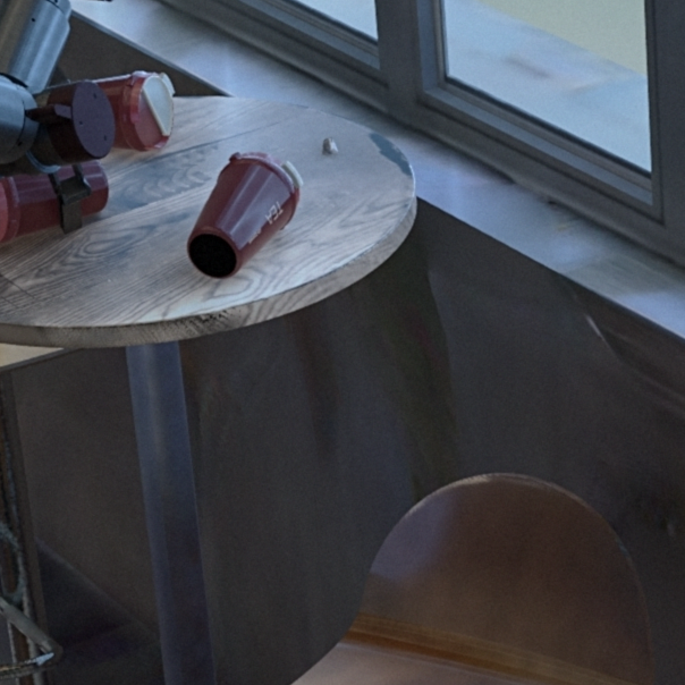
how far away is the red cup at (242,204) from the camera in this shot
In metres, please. 3.46 metres
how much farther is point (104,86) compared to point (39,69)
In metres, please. 0.53 metres
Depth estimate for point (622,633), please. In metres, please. 3.51 metres
